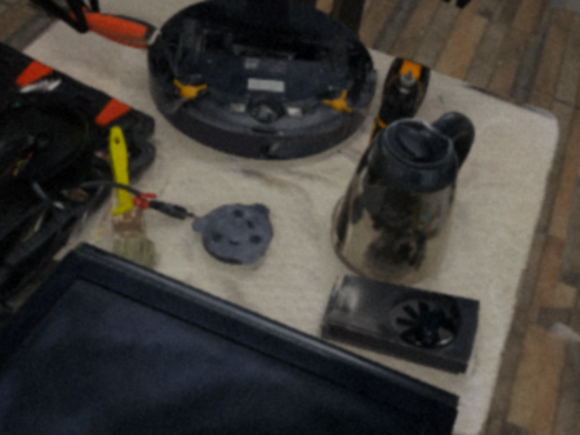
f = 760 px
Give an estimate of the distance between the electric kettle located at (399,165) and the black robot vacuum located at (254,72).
Best guess: 34.8 cm.
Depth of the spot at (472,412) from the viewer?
Roughly 85.7 cm.
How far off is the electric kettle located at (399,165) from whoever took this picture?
Looks like 85.5 cm.
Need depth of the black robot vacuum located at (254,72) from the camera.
That's 111.6 cm.
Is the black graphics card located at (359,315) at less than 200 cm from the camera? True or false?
true
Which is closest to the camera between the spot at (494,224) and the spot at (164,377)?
It's the spot at (164,377).
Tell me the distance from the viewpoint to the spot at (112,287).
It's about 85.7 cm away.
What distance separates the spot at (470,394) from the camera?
Looks like 87.3 cm.
